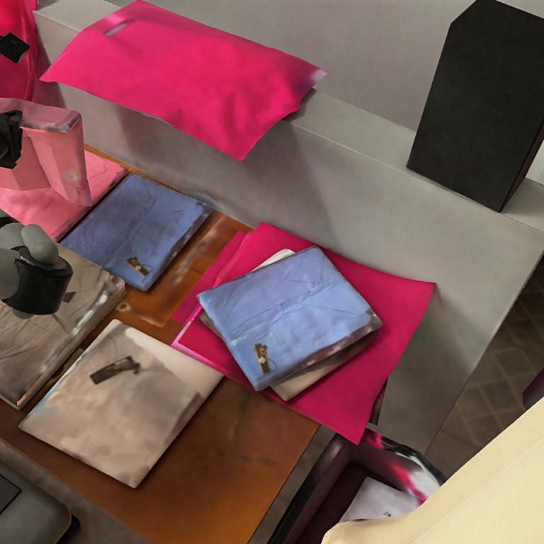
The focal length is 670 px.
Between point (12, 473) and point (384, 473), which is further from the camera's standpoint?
point (12, 473)

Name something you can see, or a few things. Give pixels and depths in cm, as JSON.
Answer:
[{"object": "blue folded shirt", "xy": [265, 303], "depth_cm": 135.7}, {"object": "black loudspeaker", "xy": [482, 81], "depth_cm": 105.4}, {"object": "large pink bag", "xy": [183, 54], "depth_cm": 138.1}, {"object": "pink mailer bag", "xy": [194, 355], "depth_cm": 131.8}]

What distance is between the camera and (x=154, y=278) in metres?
1.421

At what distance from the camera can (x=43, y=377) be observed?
4.070ft

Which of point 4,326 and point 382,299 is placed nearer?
point 4,326

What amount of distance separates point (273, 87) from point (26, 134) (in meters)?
0.502

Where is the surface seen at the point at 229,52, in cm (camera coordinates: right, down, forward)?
(-8.8, -45.6, 140.2)

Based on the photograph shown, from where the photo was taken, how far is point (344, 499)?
134.4 cm

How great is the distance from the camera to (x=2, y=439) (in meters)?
1.181

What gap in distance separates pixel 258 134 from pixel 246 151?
0.162ft

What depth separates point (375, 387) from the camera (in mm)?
1297

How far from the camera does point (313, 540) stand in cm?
128.9

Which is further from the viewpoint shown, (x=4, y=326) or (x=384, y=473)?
(x=384, y=473)

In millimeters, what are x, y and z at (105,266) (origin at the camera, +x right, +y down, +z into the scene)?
(-351, -11, 1425)

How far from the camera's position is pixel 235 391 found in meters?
1.280

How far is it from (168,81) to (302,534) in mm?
915

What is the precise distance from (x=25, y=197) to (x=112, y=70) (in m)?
0.388

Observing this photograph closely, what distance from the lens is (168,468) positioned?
1169 mm
